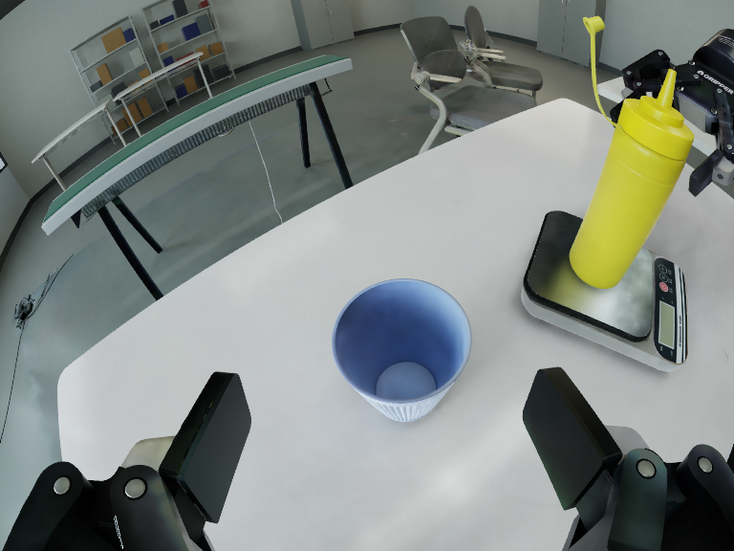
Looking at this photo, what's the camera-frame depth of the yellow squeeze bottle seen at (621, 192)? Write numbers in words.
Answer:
one hundred eighty-one millimetres
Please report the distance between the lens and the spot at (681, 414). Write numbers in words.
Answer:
one hundred eighty-six millimetres
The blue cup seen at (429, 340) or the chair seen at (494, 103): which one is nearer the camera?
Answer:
the blue cup
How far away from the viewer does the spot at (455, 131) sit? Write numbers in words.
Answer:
one thousand two hundred thirteen millimetres
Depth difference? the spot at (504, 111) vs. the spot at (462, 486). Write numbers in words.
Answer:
nine hundred ninety-five millimetres
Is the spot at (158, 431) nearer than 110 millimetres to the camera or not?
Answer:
no
